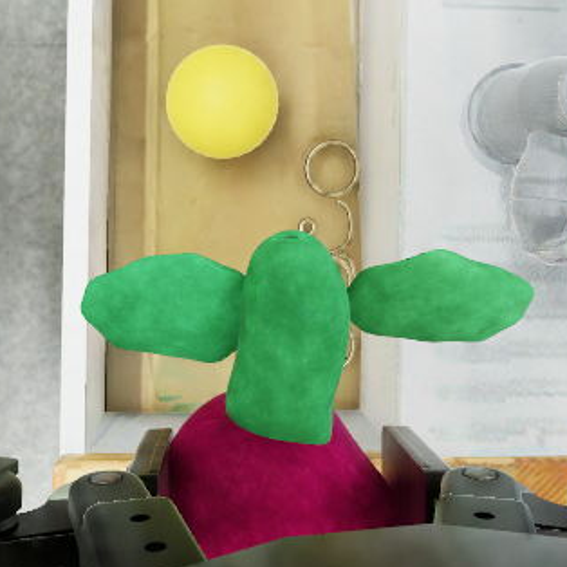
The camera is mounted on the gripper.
gripper aperture needed for the yellow ball in cm? Tell me briefly.
Answer: The yellow ball: about 5.9 cm.
distance camera the metal rings near column 351, row 275
(Unit: cm) Tell me briefly.
Answer: 42.6 cm.
How far is it from the purple toy vegetable near column 242, row 488 over to the metal rings near column 351, row 275 in cm? Tell me briefly.
Answer: Approximately 30.2 cm.
